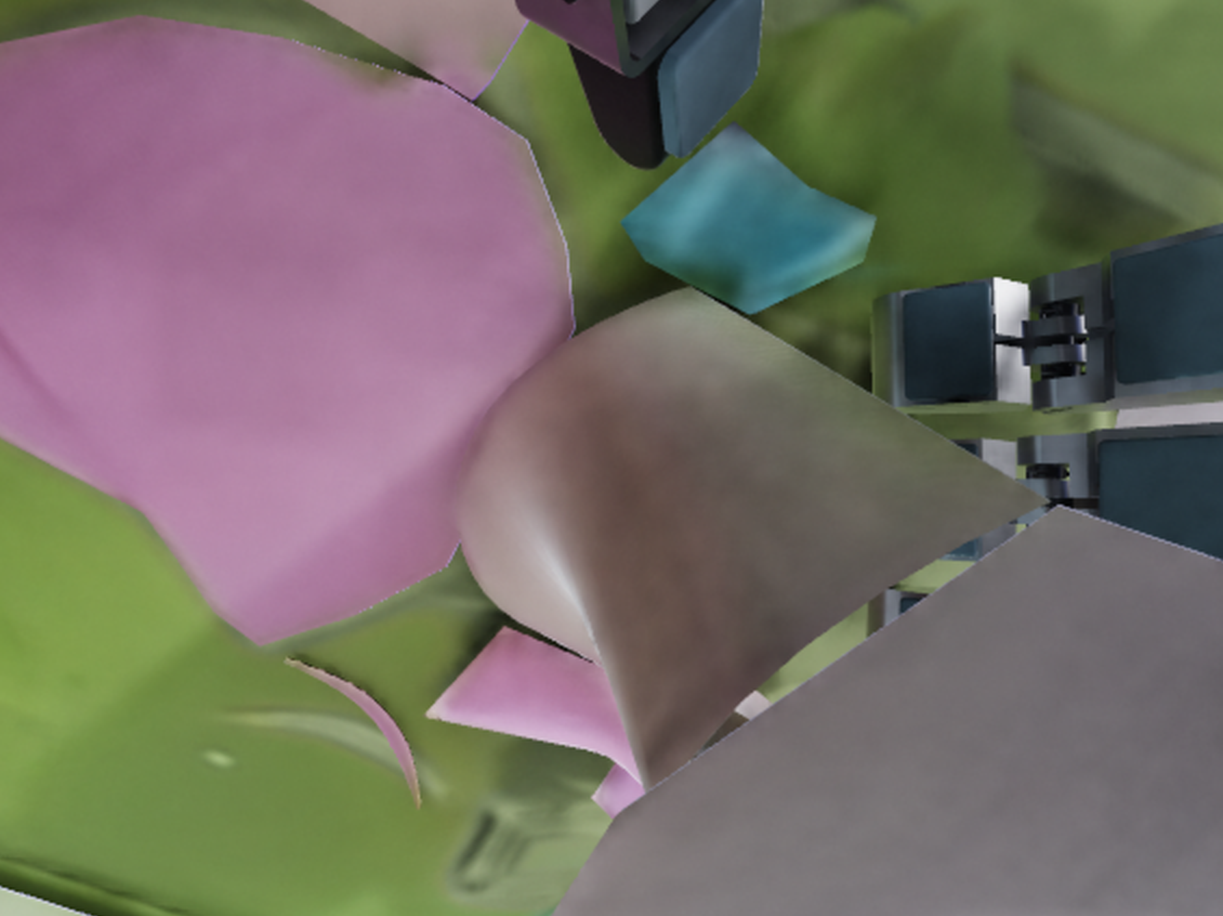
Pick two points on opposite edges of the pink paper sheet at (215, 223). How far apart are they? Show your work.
Physical size ≈ 10.2 cm
Edge pixels: (49, 465), (333, 52)
Size in the image = √((333 - 49)² + (465 - 52)²) = 501 px
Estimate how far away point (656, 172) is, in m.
0.132
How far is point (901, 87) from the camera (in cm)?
13.2
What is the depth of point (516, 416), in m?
0.128
